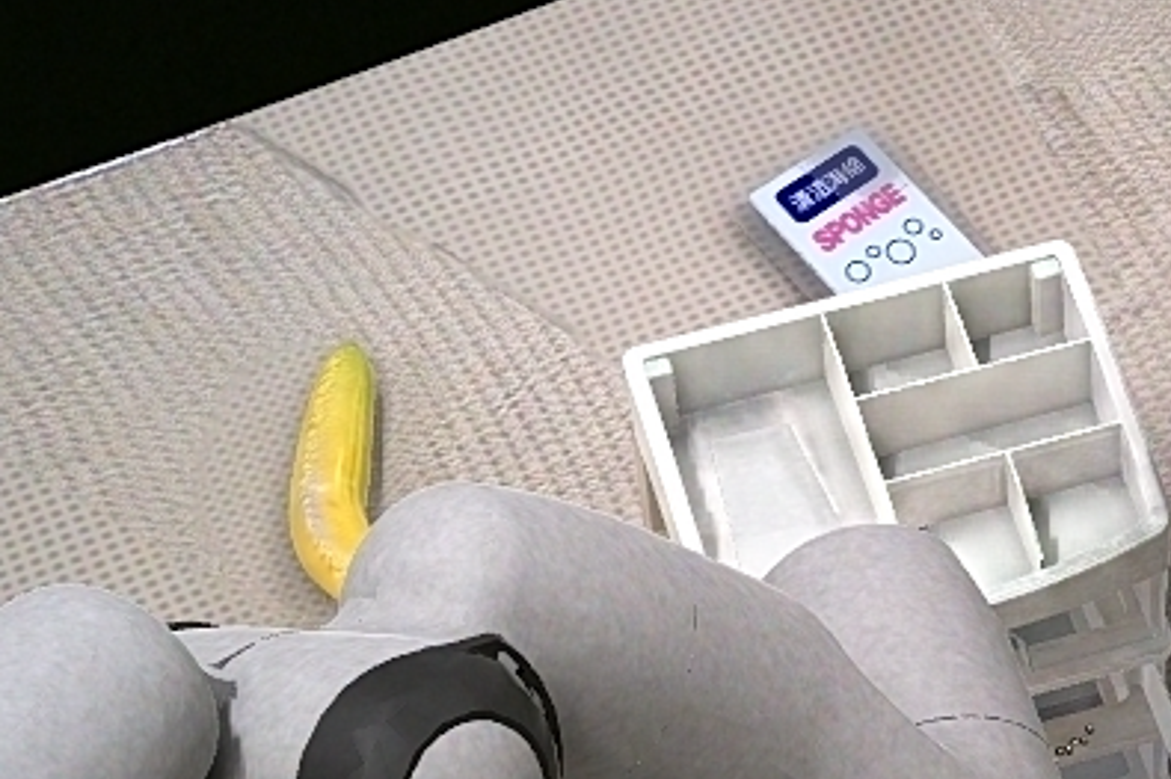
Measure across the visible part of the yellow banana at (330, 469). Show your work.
True size ≈ 3.7 cm
Endpoints: (293, 469), (370, 471)
Apparent size = √((370 − 293)² + (471 − 469)²) = 77 px
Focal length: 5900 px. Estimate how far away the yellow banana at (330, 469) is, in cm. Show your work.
Depth = focal length × true size / apparent size = 5900 × 3.7 / 77 = 283.5 cm
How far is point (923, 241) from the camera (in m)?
2.962
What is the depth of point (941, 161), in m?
3.024
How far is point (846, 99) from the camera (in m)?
3.052
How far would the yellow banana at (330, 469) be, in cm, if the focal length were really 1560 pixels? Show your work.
Depth = focal length × true size / apparent size = 1560 × 3.7 / 77 = 75.0 cm
